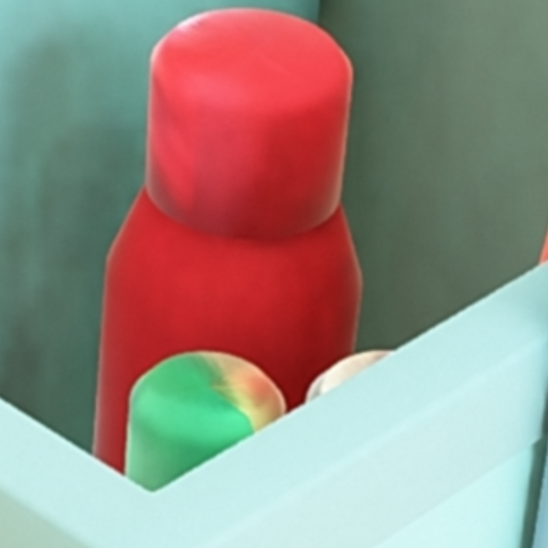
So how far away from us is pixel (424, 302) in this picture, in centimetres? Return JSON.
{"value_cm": 90.3}
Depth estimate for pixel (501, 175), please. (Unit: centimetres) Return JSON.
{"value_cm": 85.8}
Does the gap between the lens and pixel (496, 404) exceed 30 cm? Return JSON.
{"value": true}
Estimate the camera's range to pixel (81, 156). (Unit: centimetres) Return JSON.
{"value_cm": 82.5}
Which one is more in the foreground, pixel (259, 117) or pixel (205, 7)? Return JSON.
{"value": "pixel (259, 117)"}
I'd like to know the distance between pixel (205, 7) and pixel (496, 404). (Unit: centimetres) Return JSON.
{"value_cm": 39.0}
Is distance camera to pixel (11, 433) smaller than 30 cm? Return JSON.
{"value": false}
